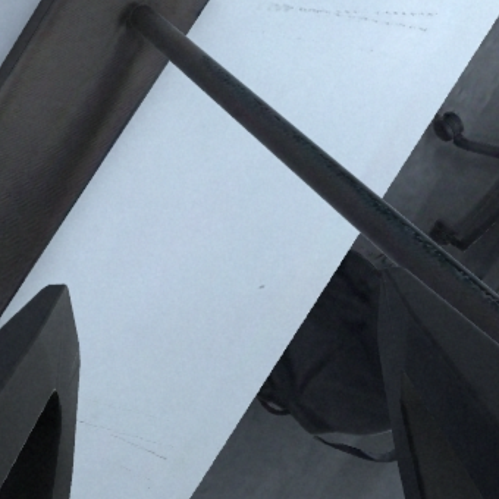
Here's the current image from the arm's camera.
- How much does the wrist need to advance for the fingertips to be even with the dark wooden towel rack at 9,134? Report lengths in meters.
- The dark wooden towel rack is 0.303 meters ahead.
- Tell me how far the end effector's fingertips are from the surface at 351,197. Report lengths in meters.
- My estimate: 0.198 meters.
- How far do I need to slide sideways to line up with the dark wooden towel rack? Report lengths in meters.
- Something like 0.112 meters left.
